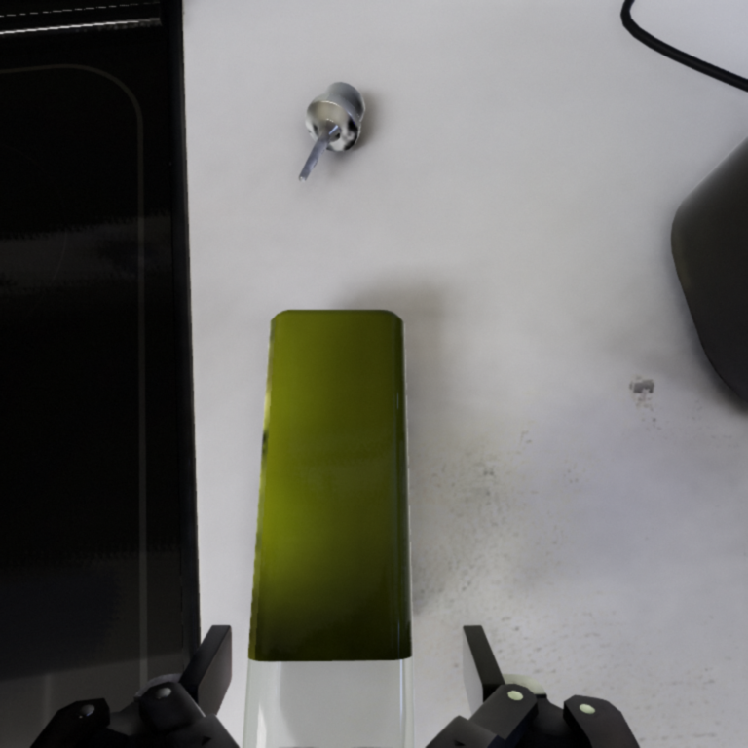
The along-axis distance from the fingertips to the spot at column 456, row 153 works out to 10.0 cm.
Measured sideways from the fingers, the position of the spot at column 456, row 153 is 5.9 cm right.
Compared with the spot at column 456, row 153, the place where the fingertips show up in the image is lower.
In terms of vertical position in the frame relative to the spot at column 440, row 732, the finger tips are further up.
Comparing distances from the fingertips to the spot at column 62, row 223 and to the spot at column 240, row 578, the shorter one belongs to the spot at column 240, row 578.
